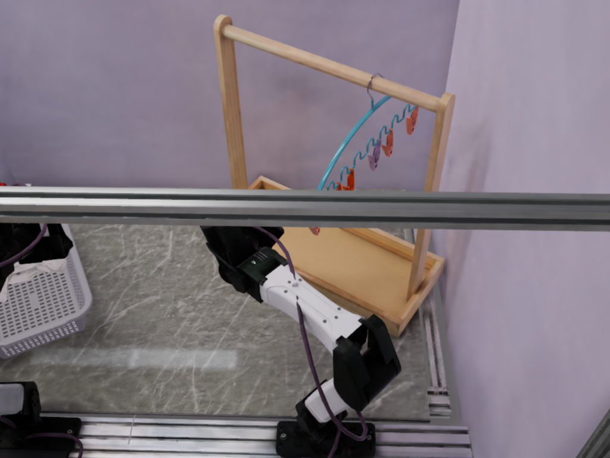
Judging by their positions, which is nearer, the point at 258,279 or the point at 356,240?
the point at 258,279

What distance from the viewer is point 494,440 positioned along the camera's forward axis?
115.6cm

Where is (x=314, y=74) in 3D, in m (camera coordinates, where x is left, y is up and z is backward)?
(-0.024, 0.381, -1.596)

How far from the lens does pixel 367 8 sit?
1475 millimetres

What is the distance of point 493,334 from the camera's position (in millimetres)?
1174

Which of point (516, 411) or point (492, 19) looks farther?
point (492, 19)

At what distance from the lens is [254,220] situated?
466 millimetres

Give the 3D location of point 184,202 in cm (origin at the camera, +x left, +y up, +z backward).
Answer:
(8.6, 1.9, -46.1)

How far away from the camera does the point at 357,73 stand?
1.23 meters

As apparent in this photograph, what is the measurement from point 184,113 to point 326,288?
0.59 meters

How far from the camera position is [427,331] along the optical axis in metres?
1.52

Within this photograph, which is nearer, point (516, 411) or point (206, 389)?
point (516, 411)

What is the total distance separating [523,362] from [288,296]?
0.38m

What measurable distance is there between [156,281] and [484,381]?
82.9 centimetres

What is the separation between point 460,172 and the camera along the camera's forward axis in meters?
1.45

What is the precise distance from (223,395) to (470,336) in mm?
542

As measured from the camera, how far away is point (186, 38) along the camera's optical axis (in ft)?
5.04
